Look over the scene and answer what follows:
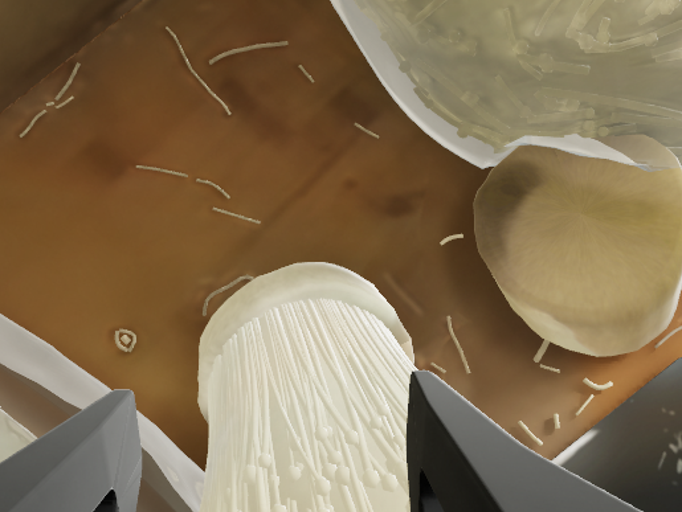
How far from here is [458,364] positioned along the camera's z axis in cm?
32.5

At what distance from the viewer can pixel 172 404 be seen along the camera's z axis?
310mm

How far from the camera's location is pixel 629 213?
0.30 meters

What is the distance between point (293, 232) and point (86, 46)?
0.415 feet

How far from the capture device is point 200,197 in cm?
34.0

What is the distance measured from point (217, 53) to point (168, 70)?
0.02 m

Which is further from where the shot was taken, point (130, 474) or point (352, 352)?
point (352, 352)

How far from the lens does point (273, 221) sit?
1.113 feet

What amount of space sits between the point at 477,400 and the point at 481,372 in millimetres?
11

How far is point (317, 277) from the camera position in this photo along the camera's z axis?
0.26 m

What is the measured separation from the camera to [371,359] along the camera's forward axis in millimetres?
223

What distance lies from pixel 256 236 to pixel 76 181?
0.258 feet

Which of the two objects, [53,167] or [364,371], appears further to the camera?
[53,167]

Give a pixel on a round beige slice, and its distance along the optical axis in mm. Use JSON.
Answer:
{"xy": [612, 282], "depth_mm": 295}

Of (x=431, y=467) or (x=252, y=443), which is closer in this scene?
(x=431, y=467)

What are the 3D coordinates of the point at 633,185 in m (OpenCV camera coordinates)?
(0.110, -0.026, 0.309)

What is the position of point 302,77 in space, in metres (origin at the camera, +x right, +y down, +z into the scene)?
(-0.017, -0.080, 0.365)

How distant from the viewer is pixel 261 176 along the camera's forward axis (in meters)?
0.35
